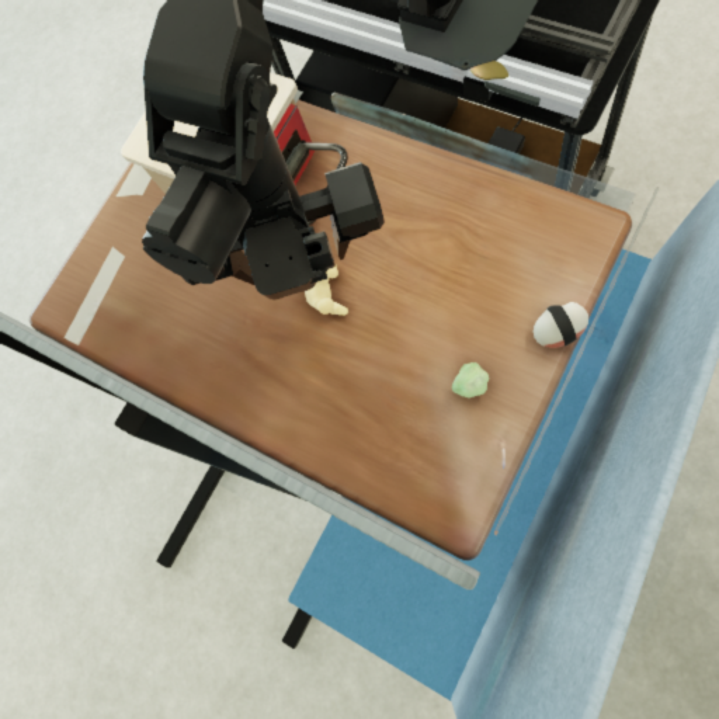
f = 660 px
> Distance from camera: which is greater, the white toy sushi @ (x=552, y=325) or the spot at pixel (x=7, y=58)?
The spot at pixel (x=7, y=58)
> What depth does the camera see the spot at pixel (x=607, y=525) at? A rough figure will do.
54 cm
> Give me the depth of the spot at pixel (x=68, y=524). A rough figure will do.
142 cm
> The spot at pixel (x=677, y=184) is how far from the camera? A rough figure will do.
140 cm
